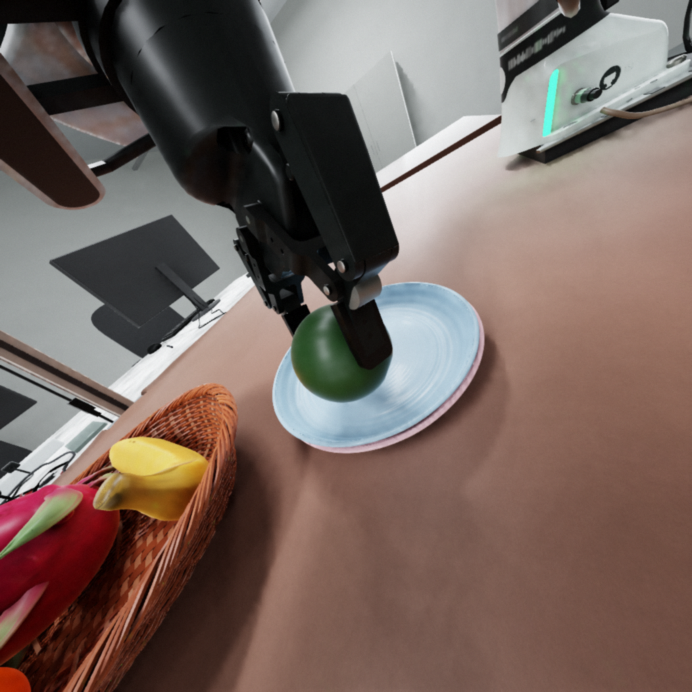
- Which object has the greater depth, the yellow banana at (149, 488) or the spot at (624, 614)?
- the yellow banana at (149, 488)
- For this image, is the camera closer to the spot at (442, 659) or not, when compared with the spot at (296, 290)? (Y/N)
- Y
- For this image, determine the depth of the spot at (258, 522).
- 0.171 m
